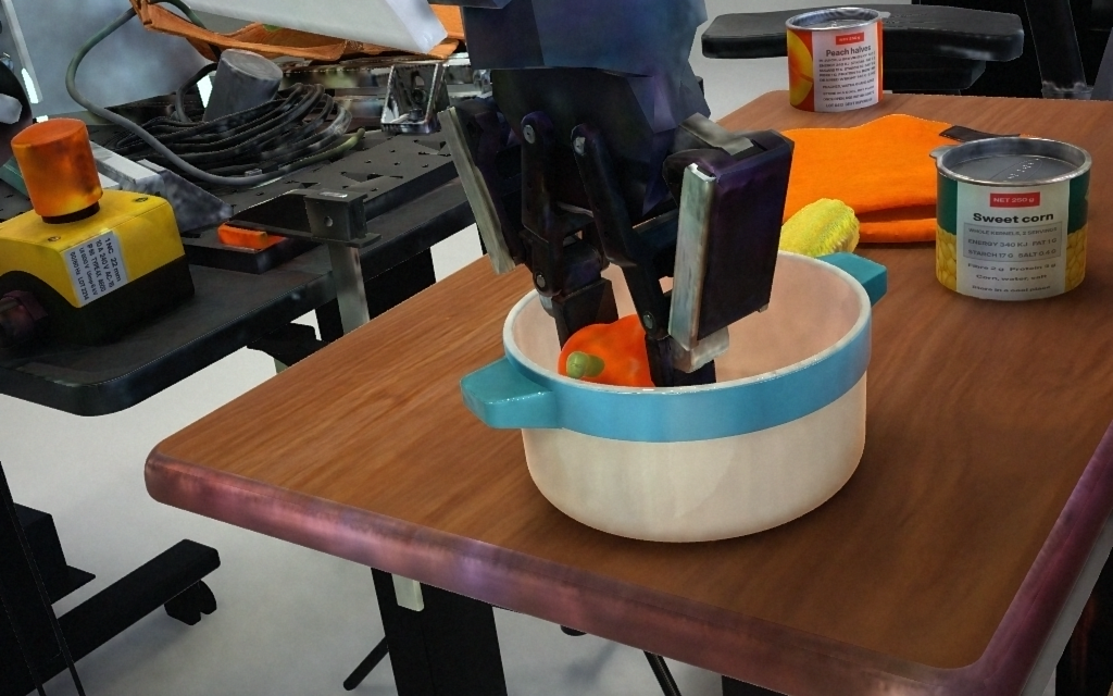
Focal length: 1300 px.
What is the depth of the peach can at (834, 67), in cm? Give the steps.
True size: about 6.3 cm
Endpoints: (788, 70), (882, 64)
Size in the image = sqrt((882 - 788)^2 + (70 - 64)^2) = 94 px
Depth = focal length * true size / size in the image = 1300 * 6.3 / 94 = 87.1 cm
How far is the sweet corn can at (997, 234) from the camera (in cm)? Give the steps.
True size: about 6.3 cm
Endpoints: (936, 234), (1086, 234)
Size in the image = 1086 - 936 = 150 px
Depth = focal length * true size / size in the image = 1300 * 6.3 / 150 = 54.6 cm
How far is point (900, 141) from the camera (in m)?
0.729
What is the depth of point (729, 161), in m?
0.343
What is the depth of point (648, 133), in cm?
36.1
